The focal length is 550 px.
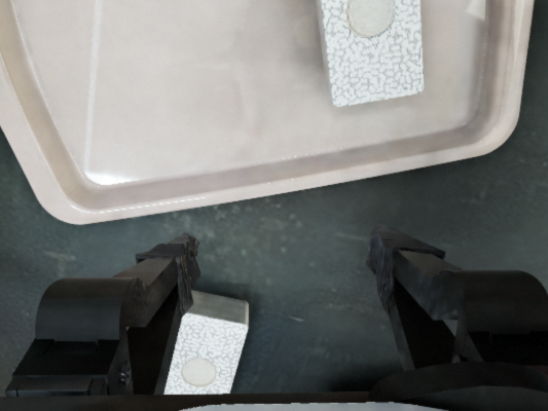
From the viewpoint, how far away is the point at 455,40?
0.769 ft

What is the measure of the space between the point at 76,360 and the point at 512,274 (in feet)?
0.32

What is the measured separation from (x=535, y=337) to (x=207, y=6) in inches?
6.83

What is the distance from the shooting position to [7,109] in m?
0.23

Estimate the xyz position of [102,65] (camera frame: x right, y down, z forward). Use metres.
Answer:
(-0.073, -0.060, 0.234)

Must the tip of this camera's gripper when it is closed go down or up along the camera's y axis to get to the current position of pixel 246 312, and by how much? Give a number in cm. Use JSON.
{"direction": "down", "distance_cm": 3.9}

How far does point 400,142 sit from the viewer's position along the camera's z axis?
25.1 centimetres

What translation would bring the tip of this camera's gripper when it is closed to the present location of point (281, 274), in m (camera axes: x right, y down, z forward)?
(0.000, 0.020, 0.082)

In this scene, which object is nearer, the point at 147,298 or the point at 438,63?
the point at 147,298

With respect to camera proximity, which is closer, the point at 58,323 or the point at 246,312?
the point at 58,323

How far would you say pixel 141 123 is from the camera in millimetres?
245

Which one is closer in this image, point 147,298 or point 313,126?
point 147,298

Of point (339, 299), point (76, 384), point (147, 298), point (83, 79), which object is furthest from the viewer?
point (339, 299)

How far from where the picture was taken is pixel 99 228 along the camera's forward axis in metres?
0.27

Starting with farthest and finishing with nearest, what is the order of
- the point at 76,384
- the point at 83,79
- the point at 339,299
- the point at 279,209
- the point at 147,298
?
the point at 339,299
the point at 279,209
the point at 83,79
the point at 147,298
the point at 76,384

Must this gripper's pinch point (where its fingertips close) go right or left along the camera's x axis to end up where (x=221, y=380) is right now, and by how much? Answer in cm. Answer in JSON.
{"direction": "left", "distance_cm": 3.0}

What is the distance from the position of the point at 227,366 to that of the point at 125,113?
0.442ft

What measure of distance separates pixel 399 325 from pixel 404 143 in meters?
0.11

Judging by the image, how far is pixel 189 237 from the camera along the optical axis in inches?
7.34

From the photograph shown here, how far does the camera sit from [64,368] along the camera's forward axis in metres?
0.11

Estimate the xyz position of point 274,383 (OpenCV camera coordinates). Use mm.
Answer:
(0, 101, 313)

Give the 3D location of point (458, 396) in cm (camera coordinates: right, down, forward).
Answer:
(2.9, 3.0, 8.8)

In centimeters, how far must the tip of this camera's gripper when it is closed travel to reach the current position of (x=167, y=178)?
8.2

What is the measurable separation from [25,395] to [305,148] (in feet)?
0.56

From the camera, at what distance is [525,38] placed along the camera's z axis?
0.746ft

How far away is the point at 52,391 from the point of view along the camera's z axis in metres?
0.11

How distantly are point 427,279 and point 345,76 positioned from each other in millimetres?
102
